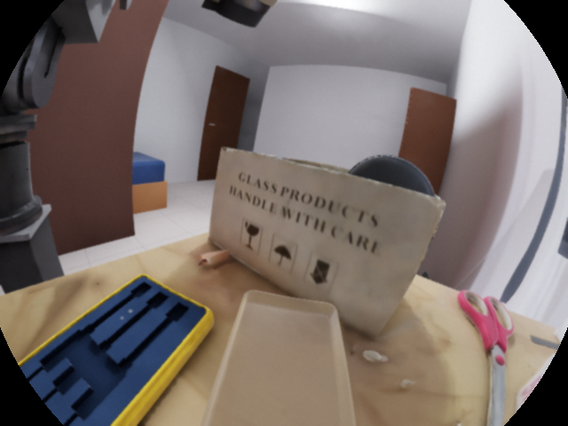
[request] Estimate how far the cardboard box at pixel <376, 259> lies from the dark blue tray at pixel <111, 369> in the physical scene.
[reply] 15.1 centimeters
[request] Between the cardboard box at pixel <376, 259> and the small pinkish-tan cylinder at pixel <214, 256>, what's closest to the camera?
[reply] The cardboard box
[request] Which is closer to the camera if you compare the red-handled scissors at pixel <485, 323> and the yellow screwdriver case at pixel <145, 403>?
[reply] The yellow screwdriver case
